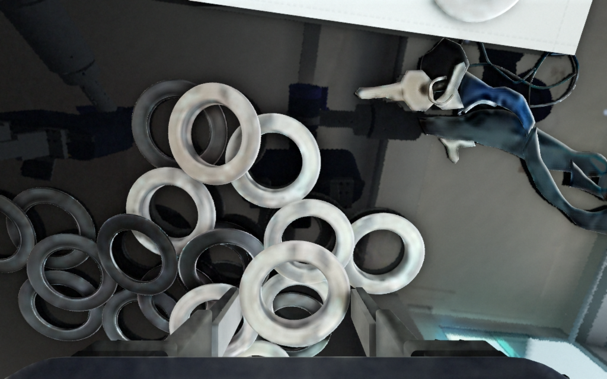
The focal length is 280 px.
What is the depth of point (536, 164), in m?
0.199
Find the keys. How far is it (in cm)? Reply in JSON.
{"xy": [453, 60], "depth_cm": 17.9}
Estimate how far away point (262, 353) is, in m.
0.222
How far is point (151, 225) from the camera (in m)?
0.197
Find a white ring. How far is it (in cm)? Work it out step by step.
Pixel: (336, 305)
Opposite edges: (255, 332), (333, 254)
Apparent size = √((333 − 255)² + (332 − 254)²) = 110 px
Real size ≈ 6.5 cm
Depth = focal length × real size ÷ apparent size = 280 × 6.5 ÷ 110 = 16.5 cm
